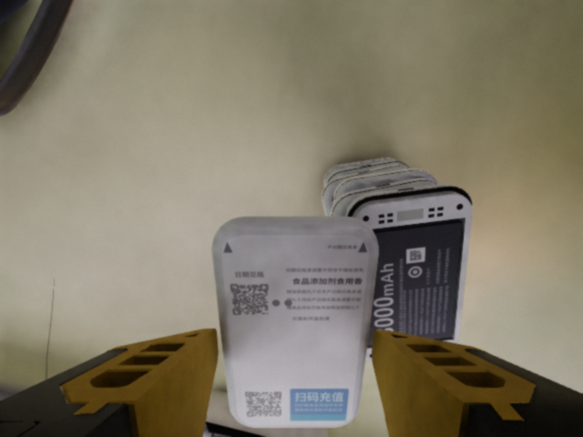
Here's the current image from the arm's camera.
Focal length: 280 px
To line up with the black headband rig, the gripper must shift left.
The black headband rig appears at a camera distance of 16cm.
